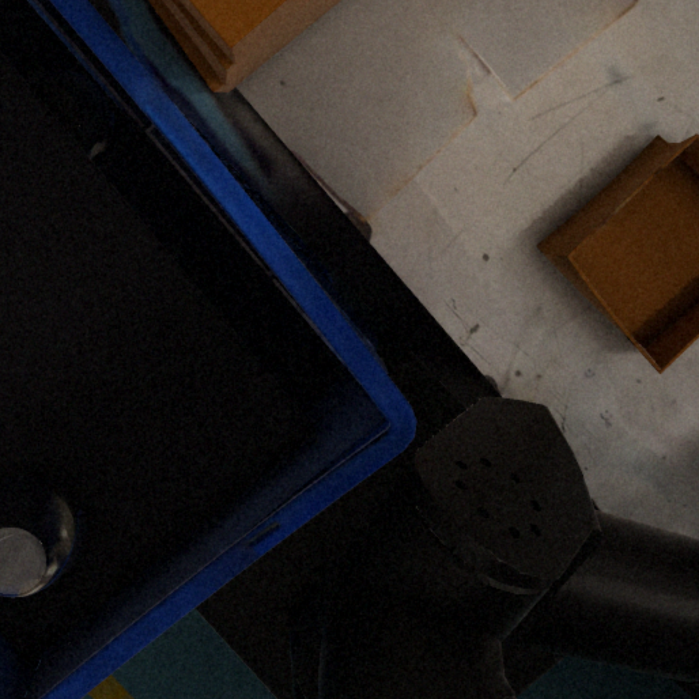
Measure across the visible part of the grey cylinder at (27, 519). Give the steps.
True span ~ 8.6 cm
Opposite edges: (27, 476), (27, 595)
Span in the image = 595 - 476 = 119 px
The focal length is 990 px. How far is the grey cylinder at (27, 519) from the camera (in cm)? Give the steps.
Depth = focal length * true span / span in the image = 990 * 8.6 / 119 = 71.5 cm
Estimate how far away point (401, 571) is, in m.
0.400
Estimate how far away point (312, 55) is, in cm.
77.6
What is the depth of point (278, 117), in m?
0.779
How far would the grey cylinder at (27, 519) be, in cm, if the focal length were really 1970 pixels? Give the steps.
Depth = focal length * true span / span in the image = 1970 * 8.6 / 119 = 142.4 cm
